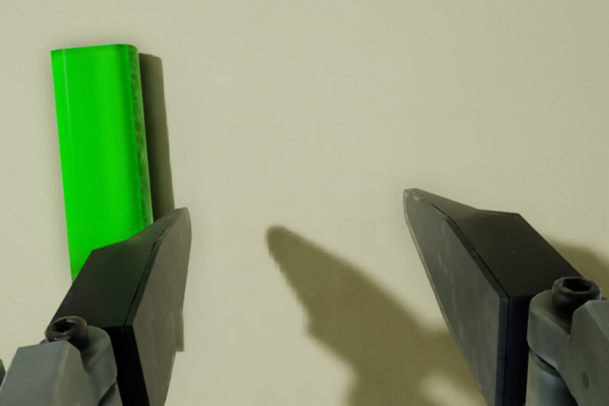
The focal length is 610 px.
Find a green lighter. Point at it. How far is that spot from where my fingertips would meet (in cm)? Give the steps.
Where the fingertips would meet: at (295, 208), depth ≈ 14.2 cm
Green lighter: at (113, 104), depth ≈ 16.0 cm
Ahead = object depth - fingertip depth = 16.0 - 14.2 = 1.8 cm
Right of the fingertips ≈ -4.7 cm
Down from the fingertips ≈ -2.7 cm
Straight-line distance = √(ahead² + right² + down²) = √(1.8² + (-4.7)² + (-2.7)²) = 5.7 cm
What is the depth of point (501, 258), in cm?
9.0
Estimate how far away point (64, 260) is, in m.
0.175
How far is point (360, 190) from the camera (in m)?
0.169
